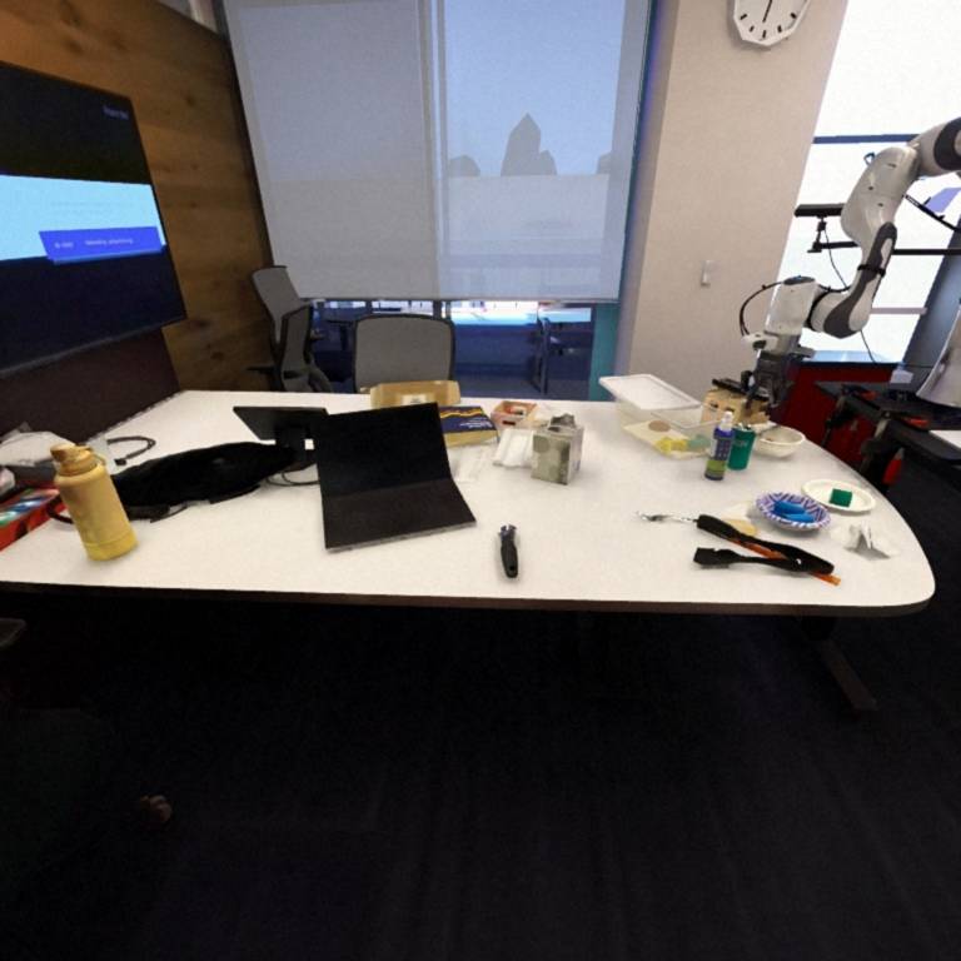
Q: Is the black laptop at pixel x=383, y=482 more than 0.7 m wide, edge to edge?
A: Nope
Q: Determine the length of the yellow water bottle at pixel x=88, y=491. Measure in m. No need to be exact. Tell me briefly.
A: Tip to tip, the yellow water bottle at pixel x=88, y=491 measures about 0.3 m.
